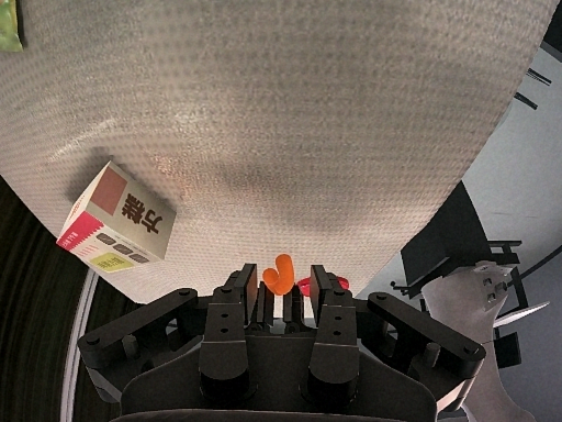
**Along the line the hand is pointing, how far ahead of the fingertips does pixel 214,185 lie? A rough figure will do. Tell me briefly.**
10 cm or so.

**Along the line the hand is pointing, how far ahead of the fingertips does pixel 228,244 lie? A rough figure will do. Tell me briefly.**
19 cm or so.

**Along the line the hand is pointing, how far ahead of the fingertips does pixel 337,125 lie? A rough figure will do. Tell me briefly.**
5 cm or so.

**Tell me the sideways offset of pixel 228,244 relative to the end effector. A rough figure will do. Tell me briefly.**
Probably 8 cm to the left.

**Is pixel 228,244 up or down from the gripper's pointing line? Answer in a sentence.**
It's down in the gripper's frame.

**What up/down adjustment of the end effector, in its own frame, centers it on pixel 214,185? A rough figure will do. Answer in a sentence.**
Shift 5 cm up.

